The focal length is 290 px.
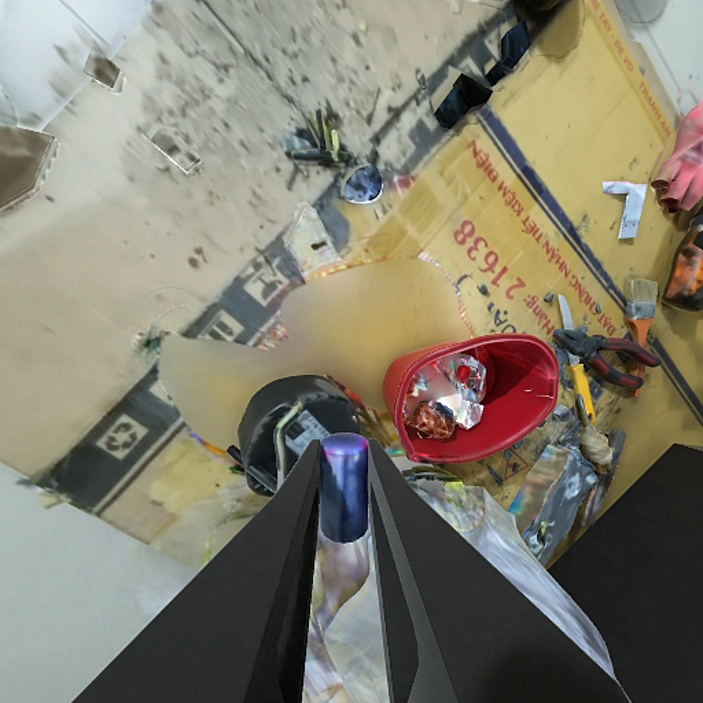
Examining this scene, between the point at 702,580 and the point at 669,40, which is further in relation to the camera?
the point at 669,40

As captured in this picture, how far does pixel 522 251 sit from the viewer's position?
393mm

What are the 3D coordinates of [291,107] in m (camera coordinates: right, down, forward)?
(-0.066, -0.270, 0.316)

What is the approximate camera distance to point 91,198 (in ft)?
0.912

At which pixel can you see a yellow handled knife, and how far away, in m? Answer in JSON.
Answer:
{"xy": [577, 374], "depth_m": 0.424}

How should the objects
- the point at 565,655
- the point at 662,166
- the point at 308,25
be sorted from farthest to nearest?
the point at 662,166
the point at 308,25
the point at 565,655

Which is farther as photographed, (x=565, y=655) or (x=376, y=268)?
(x=376, y=268)

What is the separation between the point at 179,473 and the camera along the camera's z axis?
1.015 feet

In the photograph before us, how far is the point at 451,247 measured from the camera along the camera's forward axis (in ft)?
1.199

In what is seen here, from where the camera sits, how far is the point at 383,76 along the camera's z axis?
1.100 ft

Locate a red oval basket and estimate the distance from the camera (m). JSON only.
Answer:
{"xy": [523, 364], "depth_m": 0.350}

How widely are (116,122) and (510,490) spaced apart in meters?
0.645

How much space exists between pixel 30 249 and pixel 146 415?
187 mm

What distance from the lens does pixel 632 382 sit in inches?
17.20

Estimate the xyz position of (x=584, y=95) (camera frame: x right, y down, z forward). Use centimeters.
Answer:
(32.6, -35.9, 40.0)

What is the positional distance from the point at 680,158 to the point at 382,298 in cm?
50.9

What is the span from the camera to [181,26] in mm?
287

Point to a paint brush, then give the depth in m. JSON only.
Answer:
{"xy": [636, 313], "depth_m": 0.439}

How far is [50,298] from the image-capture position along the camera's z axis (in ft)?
0.897

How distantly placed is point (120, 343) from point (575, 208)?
23.72 inches
